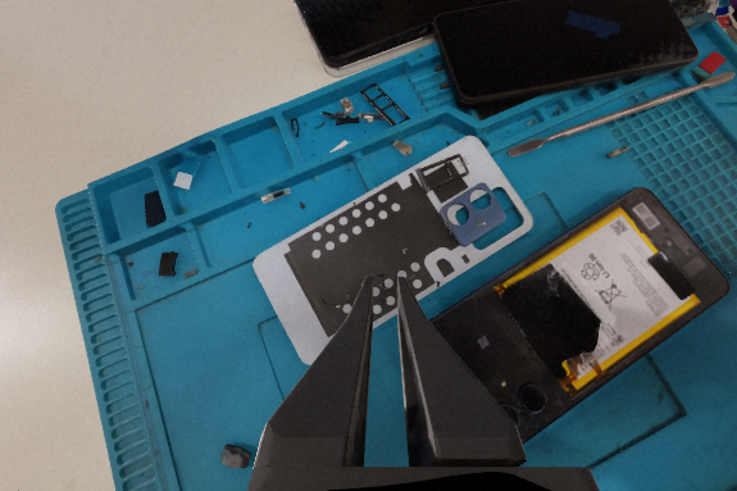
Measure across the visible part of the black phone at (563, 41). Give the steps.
True size: about 16.5 cm
Endpoints: (442, 63), (681, 21)
Apparent size = sqrt((681 - 442)^2 + (63 - 21)^2) = 243 px
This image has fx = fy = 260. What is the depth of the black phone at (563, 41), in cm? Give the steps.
Distance from the camera = focal length * true size / apparent size = 260 * 16.5 / 243 = 17.7 cm
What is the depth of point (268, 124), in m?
0.17
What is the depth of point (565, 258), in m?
0.15
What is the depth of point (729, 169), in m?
0.17
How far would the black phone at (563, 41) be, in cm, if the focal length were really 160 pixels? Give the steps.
Distance from the camera = focal length * true size / apparent size = 160 * 16.5 / 243 = 10.9 cm
